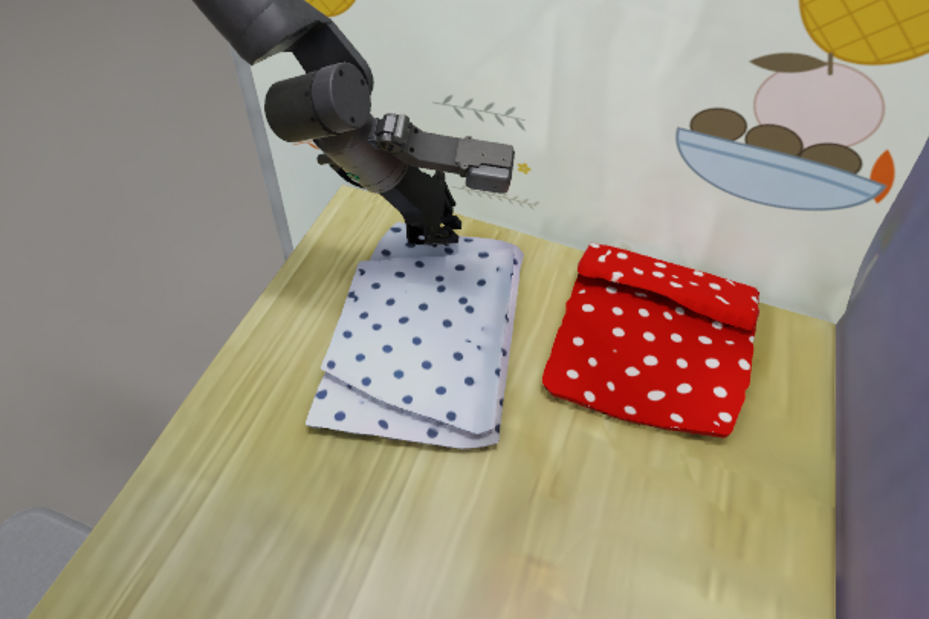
1. Determine whether the red polka dot skirt at (671, 327) is narrower than 30 centimeters.
yes
2. For the log: distance between the white polka dot skirt at (442, 326) and the red polka dot skirt at (671, 327)? A rough figure will do.
24 centimeters
